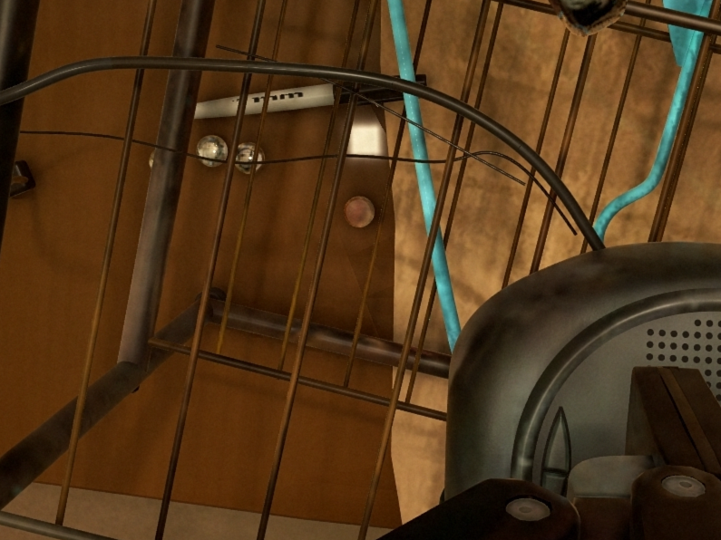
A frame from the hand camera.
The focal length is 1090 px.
Identify whichever of the spot at pixel x=153, y=514 and the spot at pixel x=704, y=188 lies farther from the camera. Tell me briefly. The spot at pixel x=153, y=514, it's more distant.
Give me the depth of the spot at pixel x=139, y=486. Tell me briefly. Its depth is about 68.1 centimeters.
Tell me how far into the scene the spot at pixel x=599, y=109 sits, measured from the camera. Tell me briefly. Roughly 59.3 centimeters.
What's the distance to the spot at pixel x=633, y=136 from the camera position? Tell me briefly. I'd say 59.4 centimeters.
I want to know how far the spot at pixel x=254, y=507 is from the camera. Tell me briefly. About 67.4 centimeters from the camera.
